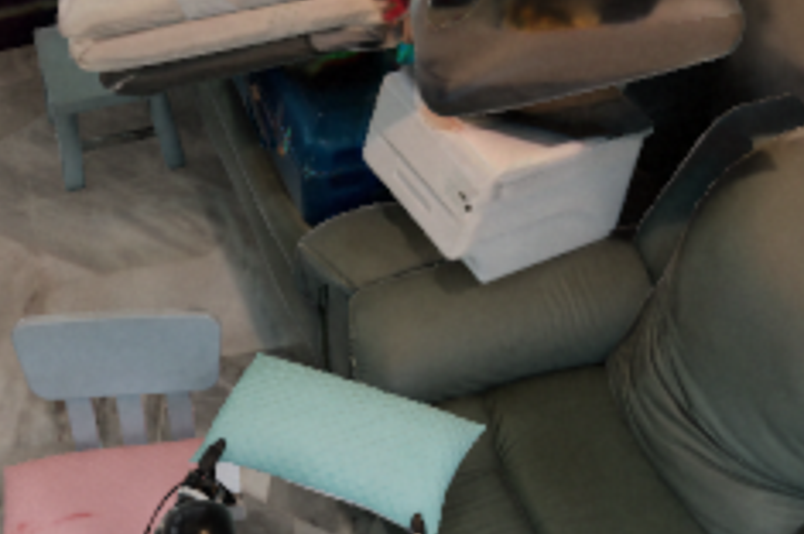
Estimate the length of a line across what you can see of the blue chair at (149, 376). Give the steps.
Physical size ≈ 35.5 cm
Edge pixels: (27, 385), (218, 372)
Apparent size = √((218 − 27)² + (385 − 372)²) = 191 px
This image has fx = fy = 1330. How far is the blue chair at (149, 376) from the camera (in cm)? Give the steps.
Depth = focal length × physical size ÷ apparent size = 1330 × 35.5 ÷ 191 = 247.2 cm
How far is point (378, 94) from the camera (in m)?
2.704
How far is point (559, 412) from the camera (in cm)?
262.6
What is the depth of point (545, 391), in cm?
265.9
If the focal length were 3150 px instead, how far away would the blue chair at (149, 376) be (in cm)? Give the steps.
Depth = focal length × physical size ÷ apparent size = 3150 × 35.5 ÷ 191 = 585.5 cm
